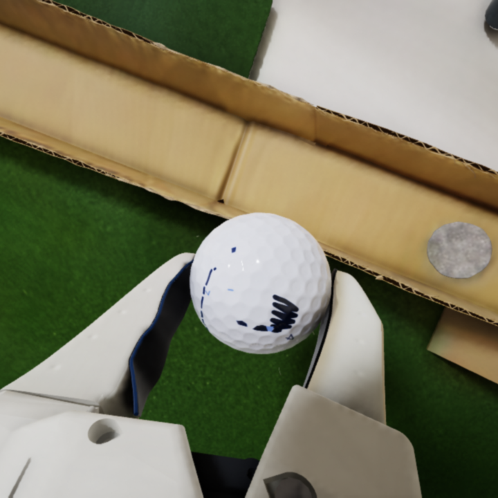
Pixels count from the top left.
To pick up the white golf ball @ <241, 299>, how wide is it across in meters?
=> around 0.039m
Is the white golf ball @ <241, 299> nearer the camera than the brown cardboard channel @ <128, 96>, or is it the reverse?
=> the white golf ball
